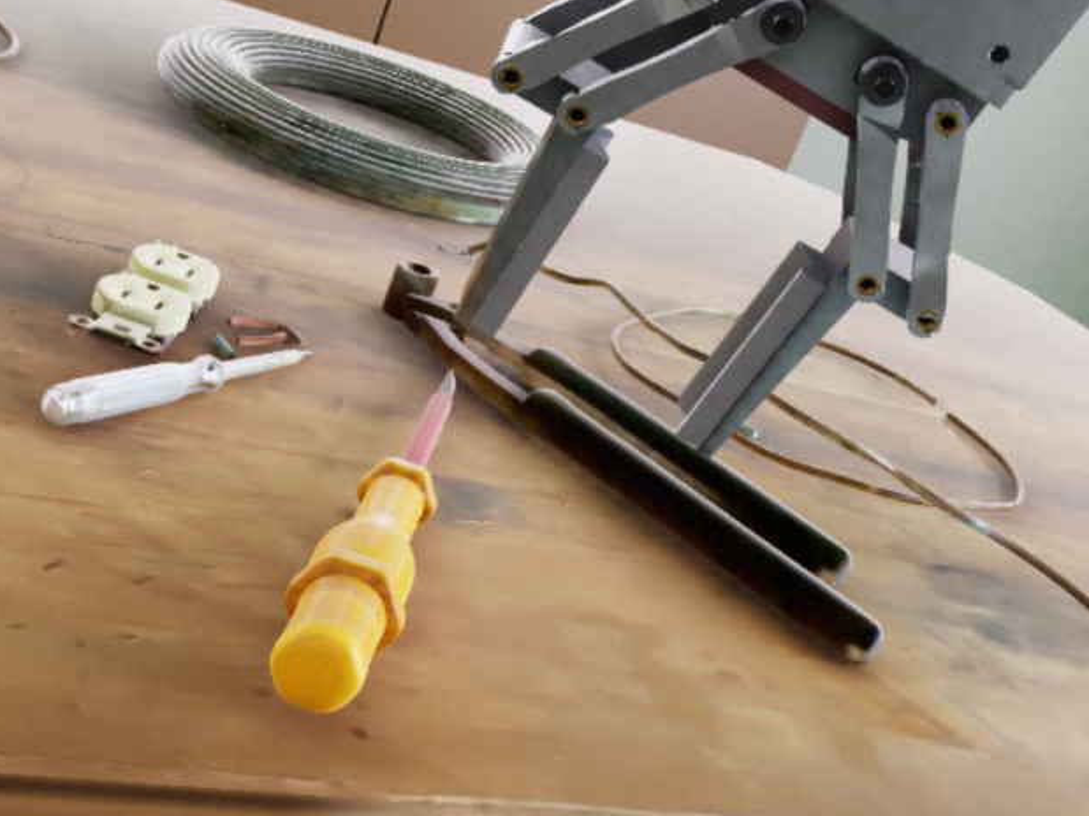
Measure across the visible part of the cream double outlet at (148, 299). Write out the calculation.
Actual size ≈ 3.2 cm
Edge pixels: (119, 274), (185, 332)
Size in the image = √((185 − 119)² + (332 − 274)²) = 88 px
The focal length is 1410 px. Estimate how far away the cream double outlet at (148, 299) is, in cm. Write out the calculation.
Distance = focal length × actual size / size in the image = 1410 × 3.2 / 88 = 51.3 cm
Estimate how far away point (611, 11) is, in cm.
32.6
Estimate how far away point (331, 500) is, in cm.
46.3
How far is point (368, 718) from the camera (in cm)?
36.8
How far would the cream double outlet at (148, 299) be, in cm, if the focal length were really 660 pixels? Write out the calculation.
Distance = focal length × actual size / size in the image = 660 × 3.2 / 88 = 24.0 cm
